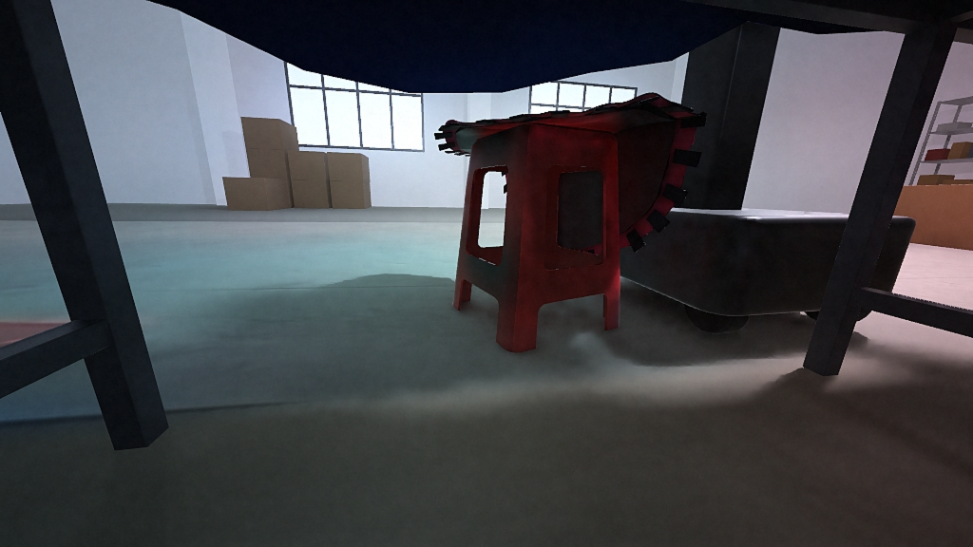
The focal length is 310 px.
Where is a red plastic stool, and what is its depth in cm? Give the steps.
Pixel: (518, 263)
Endpoints: (535, 122), (535, 337)
Size in pixels = 337 - 122 = 215 px
True size ≈ 47.4 cm
Depth = focal length × true size / size in pixels = 310 × 47.4 / 215 = 68.3 cm
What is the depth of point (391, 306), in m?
0.99
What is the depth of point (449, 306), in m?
1.01
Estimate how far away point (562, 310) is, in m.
0.99
